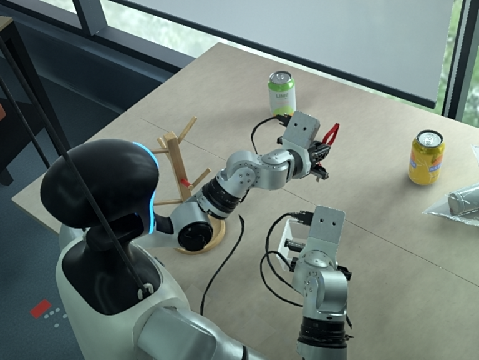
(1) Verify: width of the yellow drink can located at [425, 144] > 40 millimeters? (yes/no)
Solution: Yes
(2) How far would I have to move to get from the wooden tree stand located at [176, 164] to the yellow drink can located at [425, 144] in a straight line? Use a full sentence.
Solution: As the crow flies, the wooden tree stand located at [176, 164] to the yellow drink can located at [425, 144] is 512 millimeters.
